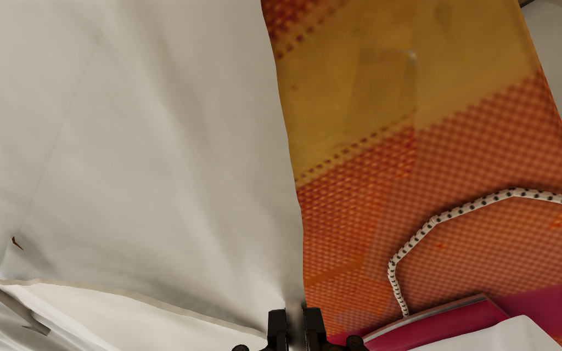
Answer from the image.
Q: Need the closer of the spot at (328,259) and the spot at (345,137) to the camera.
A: spot at (345,137)
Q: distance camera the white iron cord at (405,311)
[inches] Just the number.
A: 11.1
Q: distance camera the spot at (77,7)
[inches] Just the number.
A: 5.7
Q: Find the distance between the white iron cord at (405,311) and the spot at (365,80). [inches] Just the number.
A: 8.4
